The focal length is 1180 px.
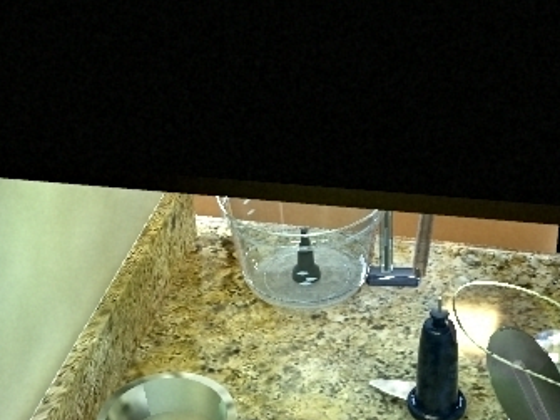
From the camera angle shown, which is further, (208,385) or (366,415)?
(366,415)

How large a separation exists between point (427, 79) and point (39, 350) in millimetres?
621

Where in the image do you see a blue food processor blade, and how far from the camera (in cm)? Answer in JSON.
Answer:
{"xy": [427, 395], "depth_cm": 127.8}

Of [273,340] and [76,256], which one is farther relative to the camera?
[273,340]

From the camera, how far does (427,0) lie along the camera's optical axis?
692 millimetres

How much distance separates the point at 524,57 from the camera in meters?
0.698

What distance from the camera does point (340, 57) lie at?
0.727m

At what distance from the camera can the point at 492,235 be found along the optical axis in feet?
10.200

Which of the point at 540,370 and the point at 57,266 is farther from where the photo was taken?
the point at 57,266

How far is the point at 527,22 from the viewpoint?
2.247 feet

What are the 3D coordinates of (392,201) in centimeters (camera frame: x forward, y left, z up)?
(77.7, -7.3, 0.5)

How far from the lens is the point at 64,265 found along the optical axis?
4.054 feet

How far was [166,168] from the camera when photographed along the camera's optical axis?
80.6 centimetres

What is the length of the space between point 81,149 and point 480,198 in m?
0.274

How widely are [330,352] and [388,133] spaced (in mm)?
695

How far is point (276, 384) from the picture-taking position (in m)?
1.367

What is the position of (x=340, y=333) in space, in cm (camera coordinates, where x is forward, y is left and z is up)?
(143.5, -7.3, -15.0)

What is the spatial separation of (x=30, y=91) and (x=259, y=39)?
6.74 inches
